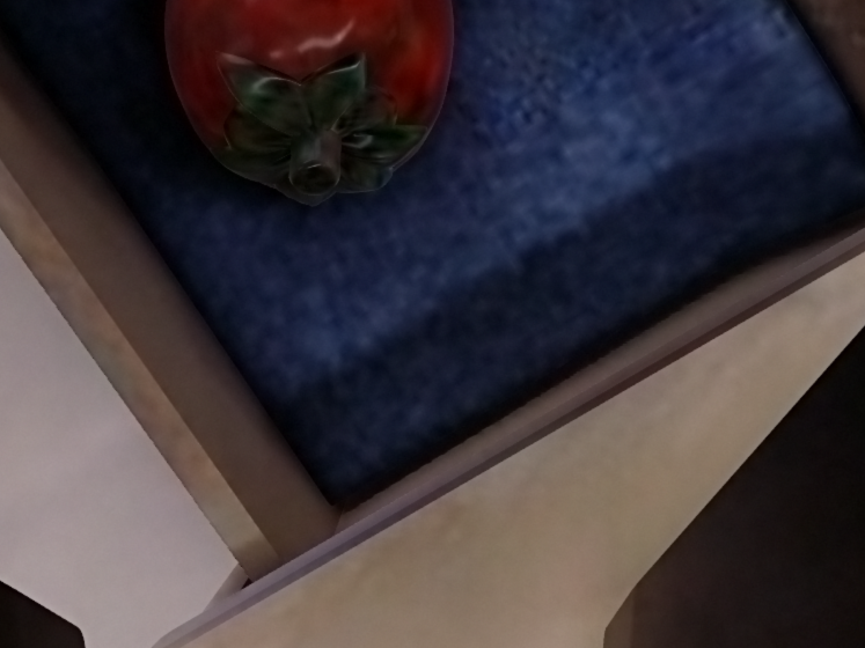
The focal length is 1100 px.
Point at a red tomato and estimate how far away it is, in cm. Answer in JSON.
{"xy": [302, 17], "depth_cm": 13.8}
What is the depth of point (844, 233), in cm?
16.7
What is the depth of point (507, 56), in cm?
17.6
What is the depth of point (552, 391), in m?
0.186
